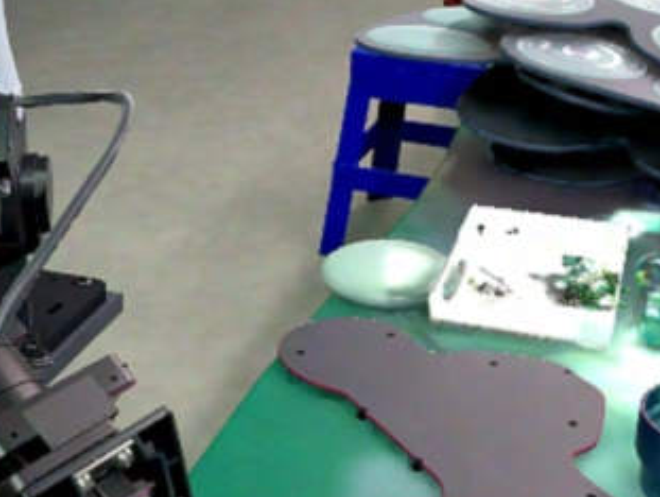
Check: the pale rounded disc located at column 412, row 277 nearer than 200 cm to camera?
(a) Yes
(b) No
(a) Yes
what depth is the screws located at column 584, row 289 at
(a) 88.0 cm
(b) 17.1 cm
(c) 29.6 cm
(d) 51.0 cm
(a) 88.0 cm
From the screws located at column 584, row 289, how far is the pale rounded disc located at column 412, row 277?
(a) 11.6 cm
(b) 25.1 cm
(a) 11.6 cm
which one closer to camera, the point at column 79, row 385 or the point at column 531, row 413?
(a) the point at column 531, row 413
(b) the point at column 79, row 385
(b) the point at column 79, row 385
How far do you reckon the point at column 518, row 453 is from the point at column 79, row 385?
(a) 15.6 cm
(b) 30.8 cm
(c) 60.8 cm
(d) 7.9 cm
(b) 30.8 cm
